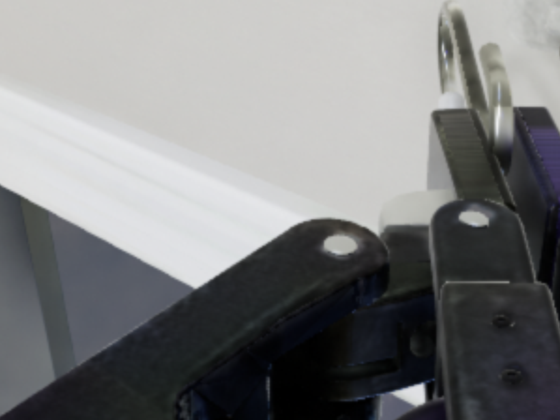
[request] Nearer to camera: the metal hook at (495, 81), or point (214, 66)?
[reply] The metal hook at (495, 81).
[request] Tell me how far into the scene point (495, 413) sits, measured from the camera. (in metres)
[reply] Around 0.086 metres.
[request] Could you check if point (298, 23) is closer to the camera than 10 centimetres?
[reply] No.
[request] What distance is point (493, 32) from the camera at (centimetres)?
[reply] Around 24.3 centimetres.
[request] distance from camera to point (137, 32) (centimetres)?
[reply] Around 35.1 centimetres.
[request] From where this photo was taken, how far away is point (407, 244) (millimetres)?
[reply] Around 132 millimetres.
